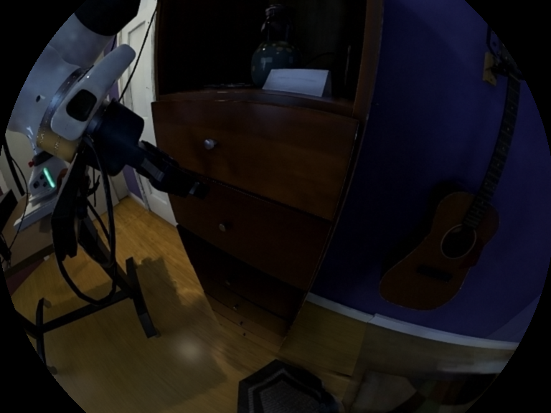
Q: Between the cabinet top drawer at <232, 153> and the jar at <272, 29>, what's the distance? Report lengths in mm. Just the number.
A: 249
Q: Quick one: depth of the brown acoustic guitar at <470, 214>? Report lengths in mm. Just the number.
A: 328
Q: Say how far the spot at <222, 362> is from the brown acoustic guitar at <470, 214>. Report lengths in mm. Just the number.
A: 1204
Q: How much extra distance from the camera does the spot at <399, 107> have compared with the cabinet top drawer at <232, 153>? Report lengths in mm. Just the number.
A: 173
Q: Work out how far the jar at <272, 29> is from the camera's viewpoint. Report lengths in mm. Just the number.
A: 242
